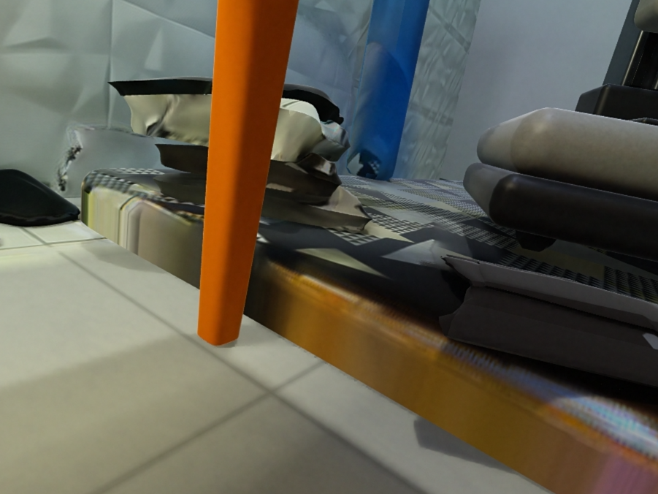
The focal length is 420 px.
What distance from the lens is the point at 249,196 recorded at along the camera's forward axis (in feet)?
1.14

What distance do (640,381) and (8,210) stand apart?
2.434ft

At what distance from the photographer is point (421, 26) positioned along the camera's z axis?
4.008 feet

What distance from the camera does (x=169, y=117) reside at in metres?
0.49

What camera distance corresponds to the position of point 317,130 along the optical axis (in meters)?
0.50

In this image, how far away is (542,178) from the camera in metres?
0.52

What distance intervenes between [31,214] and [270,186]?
0.35 m

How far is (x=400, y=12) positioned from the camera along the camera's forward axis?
1.18 m

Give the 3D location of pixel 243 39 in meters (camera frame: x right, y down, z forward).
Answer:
(-0.061, -0.147, 0.299)

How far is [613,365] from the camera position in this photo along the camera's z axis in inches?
11.17

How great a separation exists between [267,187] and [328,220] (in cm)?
9.2

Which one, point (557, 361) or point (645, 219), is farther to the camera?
point (645, 219)

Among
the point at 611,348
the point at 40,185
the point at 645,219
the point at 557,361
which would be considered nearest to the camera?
the point at 557,361

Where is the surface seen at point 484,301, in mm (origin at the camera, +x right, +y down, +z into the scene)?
(133, 46, 352)

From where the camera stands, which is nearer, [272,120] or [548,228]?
[272,120]

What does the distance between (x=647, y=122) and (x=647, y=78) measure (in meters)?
0.28

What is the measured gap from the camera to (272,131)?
0.34 meters
